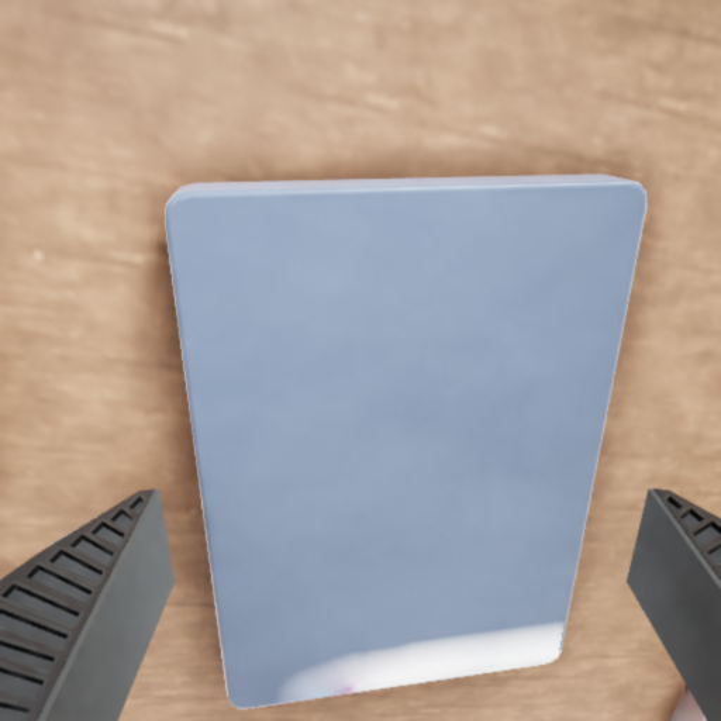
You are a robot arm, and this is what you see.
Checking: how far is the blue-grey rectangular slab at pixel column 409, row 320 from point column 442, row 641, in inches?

Estimated: 4.1 in.

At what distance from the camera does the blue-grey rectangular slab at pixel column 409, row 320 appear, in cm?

The blue-grey rectangular slab at pixel column 409, row 320 sits about 13.6 cm away.

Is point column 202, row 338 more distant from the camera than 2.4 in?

Yep.

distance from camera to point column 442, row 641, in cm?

18.0 cm or so.

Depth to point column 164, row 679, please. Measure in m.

About 0.186 m.

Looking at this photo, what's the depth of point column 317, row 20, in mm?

Estimated at 121 mm.

